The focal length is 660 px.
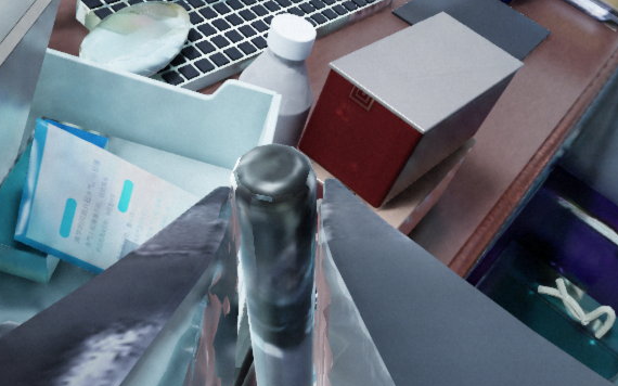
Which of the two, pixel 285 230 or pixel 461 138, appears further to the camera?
pixel 461 138

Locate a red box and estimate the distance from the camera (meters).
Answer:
(384, 149), 0.430 meters

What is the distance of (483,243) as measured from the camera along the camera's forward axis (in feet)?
1.941

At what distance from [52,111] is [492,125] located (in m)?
0.501

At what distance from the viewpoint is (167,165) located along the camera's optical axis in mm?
361

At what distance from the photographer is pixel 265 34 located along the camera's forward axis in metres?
0.676

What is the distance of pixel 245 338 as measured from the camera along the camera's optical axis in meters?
0.317

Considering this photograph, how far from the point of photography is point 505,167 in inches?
26.62

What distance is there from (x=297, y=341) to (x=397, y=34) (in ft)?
1.330

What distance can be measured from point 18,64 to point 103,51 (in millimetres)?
288

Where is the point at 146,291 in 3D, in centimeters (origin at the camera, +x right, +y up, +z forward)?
(-1.4, -0.9, 5.7)

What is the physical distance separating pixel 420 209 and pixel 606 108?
904mm

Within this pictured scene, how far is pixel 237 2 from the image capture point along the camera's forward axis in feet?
2.281

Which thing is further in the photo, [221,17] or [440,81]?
[221,17]

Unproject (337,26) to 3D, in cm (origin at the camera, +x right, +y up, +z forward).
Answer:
(3.3, 19.3, 76.0)

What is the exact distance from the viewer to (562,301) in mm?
1279

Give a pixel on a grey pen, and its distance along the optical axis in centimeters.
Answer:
[278, 181], 7.9 centimeters

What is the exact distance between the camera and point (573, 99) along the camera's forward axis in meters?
0.814

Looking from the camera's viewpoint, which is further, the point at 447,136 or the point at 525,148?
the point at 525,148
